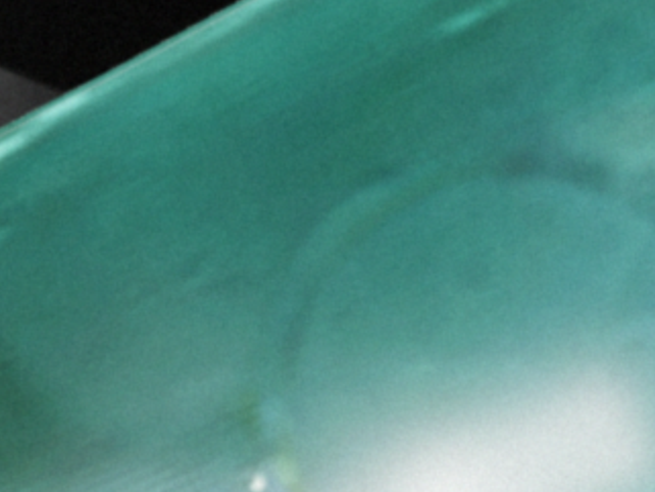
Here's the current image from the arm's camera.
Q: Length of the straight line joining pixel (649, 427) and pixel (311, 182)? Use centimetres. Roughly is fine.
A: 6 centimeters
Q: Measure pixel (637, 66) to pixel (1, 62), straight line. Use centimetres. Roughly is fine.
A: 50 centimeters
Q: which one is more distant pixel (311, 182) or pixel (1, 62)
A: Pixel (1, 62)
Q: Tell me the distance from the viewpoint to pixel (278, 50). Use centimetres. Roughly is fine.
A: 22 centimeters
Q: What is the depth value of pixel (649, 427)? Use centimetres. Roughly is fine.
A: 20 centimeters
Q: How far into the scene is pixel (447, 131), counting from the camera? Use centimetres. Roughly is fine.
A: 21 centimeters
